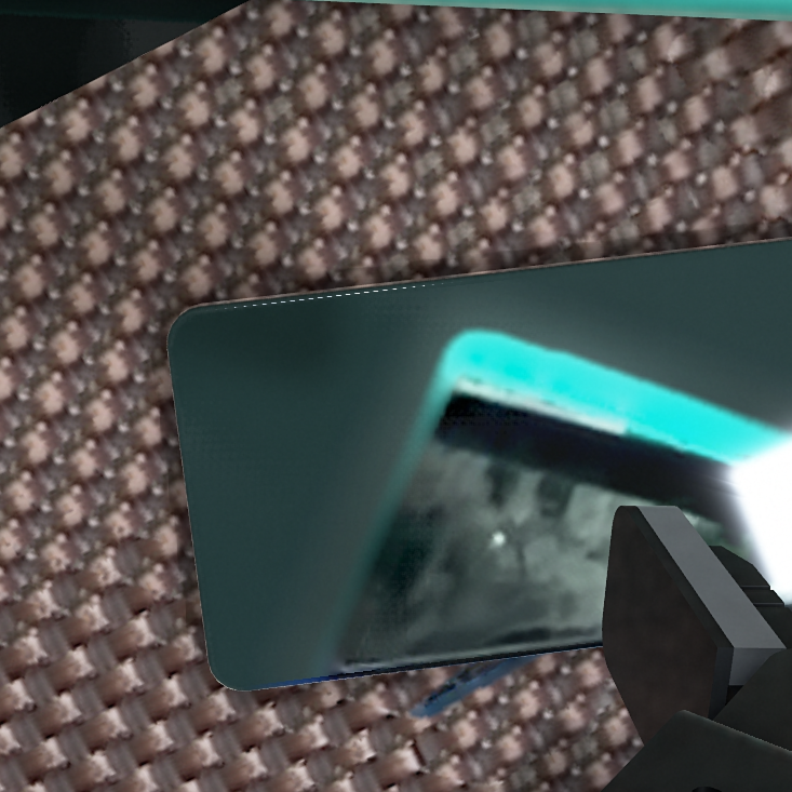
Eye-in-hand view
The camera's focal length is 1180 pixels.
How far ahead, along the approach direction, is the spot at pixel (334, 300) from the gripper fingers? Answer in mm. 70
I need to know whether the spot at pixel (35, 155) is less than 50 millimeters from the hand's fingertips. No.
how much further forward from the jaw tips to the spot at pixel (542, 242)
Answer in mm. 81
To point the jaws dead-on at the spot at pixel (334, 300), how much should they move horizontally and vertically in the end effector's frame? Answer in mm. right 10, up 16
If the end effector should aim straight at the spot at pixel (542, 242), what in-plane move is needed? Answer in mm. right 50, up 25
